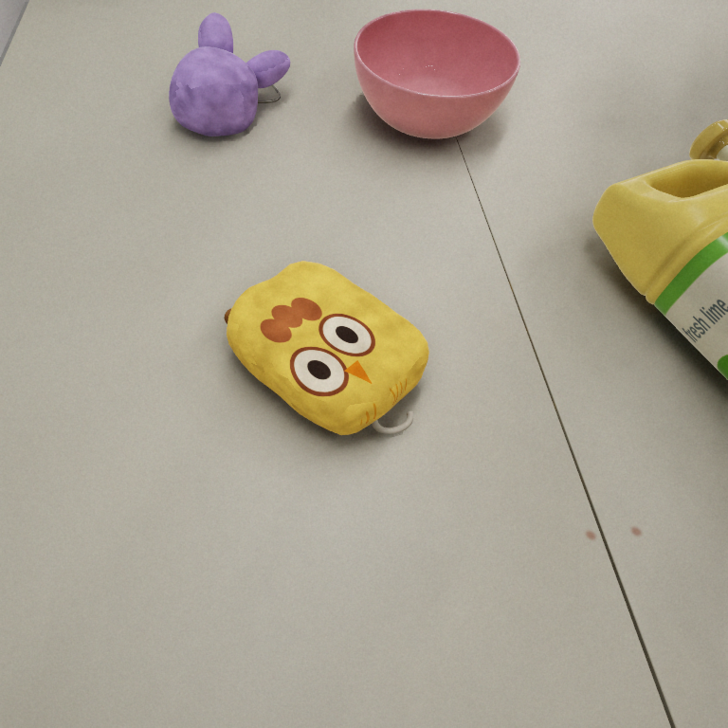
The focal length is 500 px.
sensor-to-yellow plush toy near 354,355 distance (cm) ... 25.6
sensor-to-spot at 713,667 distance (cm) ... 22.7
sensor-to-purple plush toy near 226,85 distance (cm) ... 38.0
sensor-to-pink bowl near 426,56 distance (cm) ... 45.5
